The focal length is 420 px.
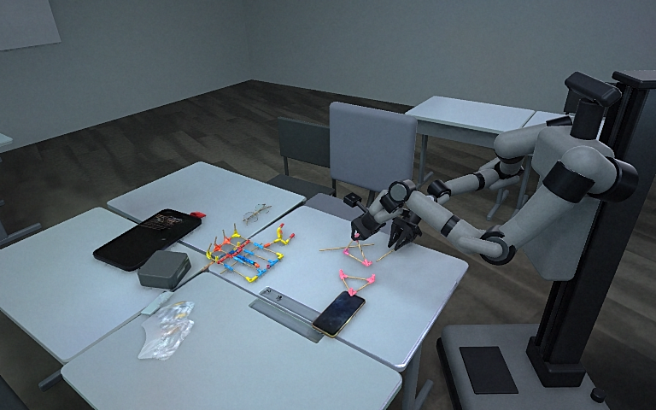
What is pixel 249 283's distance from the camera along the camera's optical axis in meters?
1.28

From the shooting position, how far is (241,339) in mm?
1091

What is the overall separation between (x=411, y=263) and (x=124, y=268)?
920mm

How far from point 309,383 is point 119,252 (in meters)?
0.84

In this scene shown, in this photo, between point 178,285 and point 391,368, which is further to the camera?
point 178,285

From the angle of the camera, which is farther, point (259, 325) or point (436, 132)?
point (436, 132)

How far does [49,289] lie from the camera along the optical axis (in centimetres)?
127.7

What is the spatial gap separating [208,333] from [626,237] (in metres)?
1.17

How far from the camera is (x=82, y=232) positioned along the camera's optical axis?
155.2 cm

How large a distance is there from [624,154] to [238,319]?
1082mm

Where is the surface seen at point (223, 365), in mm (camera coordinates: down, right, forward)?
(391, -256, 1022)

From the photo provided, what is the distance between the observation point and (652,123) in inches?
39.08

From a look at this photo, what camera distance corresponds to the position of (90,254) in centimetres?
142.9

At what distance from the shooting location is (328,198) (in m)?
2.12

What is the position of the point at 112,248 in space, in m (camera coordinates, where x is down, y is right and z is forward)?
(0.151, -0.741, 1.437)

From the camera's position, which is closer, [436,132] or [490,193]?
[436,132]

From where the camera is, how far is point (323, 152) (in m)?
2.29
